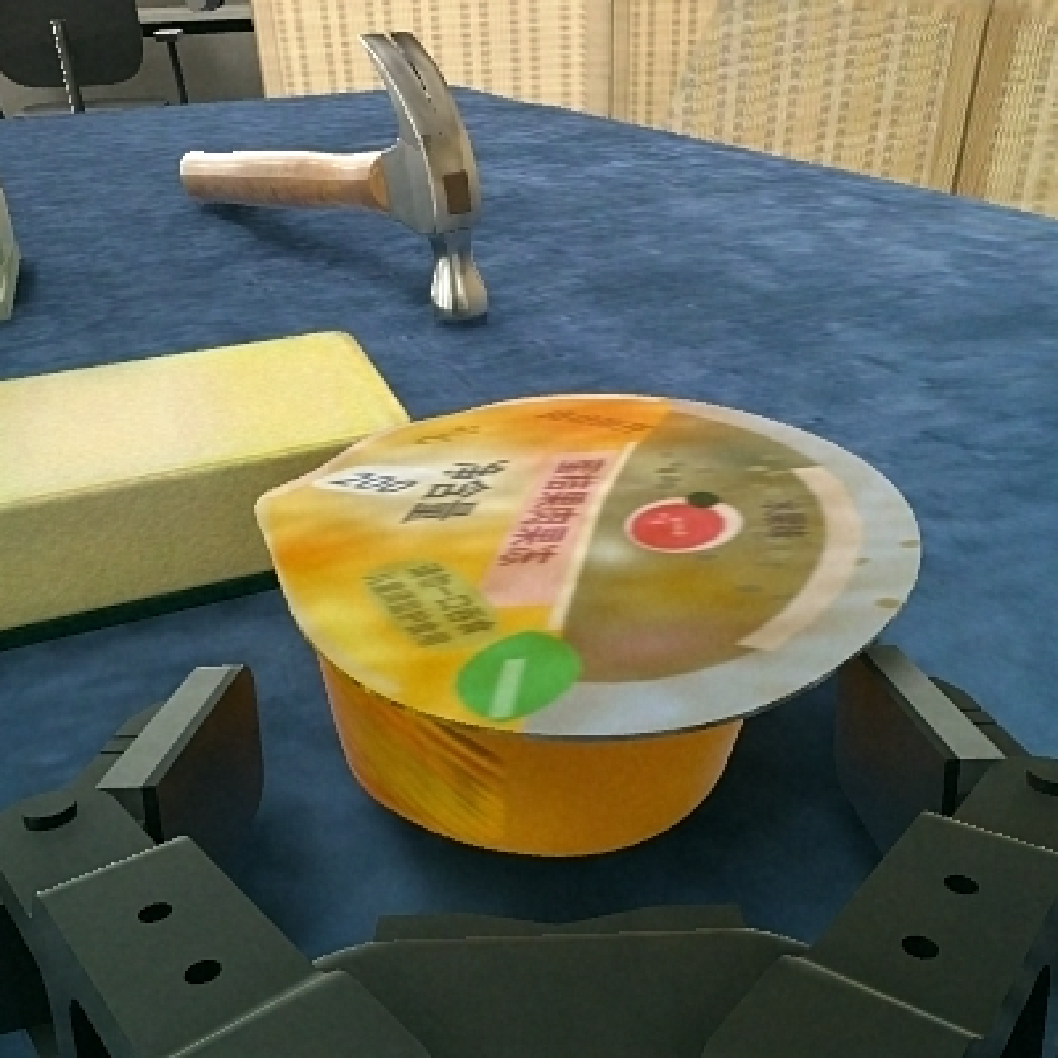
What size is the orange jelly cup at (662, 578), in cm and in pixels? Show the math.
Real span ≈ 9.4 cm
Edges: (331, 705), (896, 489)
Span in the image = sqrt((896 - 331)^2 + (705 - 489)^2) = 605 px
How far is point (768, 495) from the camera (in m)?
0.16
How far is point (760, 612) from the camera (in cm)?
12.9
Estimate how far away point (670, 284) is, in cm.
39.4
